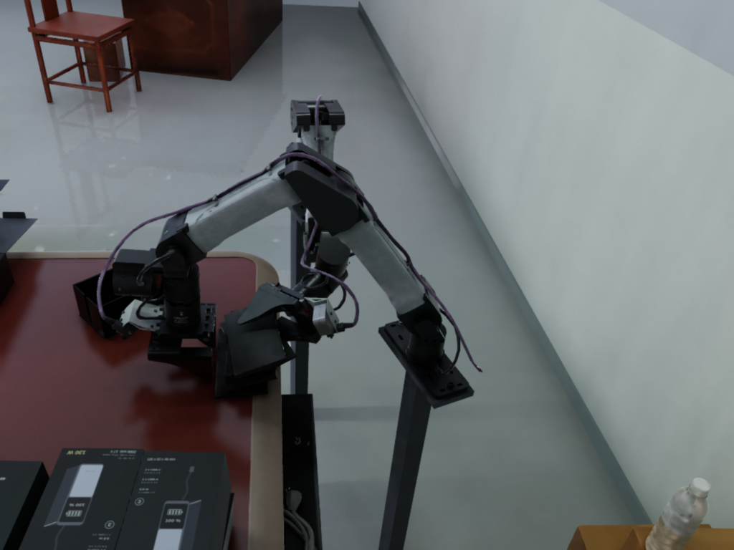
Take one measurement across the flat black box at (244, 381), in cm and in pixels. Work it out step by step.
Real span ~ 9.0 cm
Endpoints: (225, 385), (277, 375)
Span in pixels = sqrt((277 - 225)**2 + (385 - 375)**2) = 53 px
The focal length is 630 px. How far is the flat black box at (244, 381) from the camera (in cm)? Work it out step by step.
Depth = focal length * real span / span in pixels = 630 * 9.0 / 53 = 107.0 cm
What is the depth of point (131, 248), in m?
2.752
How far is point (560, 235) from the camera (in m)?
2.259
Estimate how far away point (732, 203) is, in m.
1.433
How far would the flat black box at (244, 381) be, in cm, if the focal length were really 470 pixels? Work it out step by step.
Depth = focal length * real span / span in pixels = 470 * 9.0 / 53 = 79.8 cm
